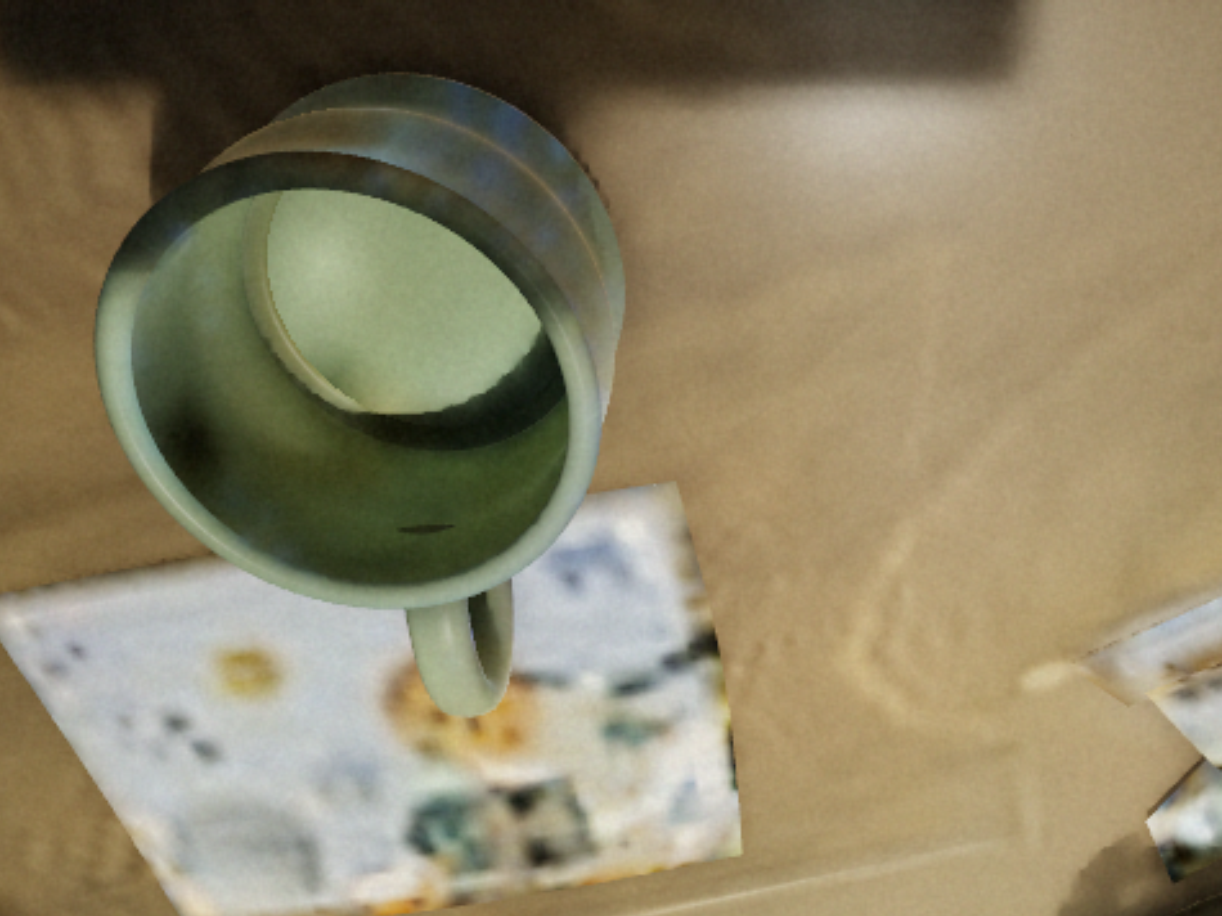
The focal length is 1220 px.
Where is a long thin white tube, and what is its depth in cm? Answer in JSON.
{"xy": [1197, 647], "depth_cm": 37.9}
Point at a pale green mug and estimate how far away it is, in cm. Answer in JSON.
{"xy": [253, 356], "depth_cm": 30.2}
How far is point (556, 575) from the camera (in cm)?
36.8
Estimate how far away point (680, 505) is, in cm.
35.5
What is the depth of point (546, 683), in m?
0.392
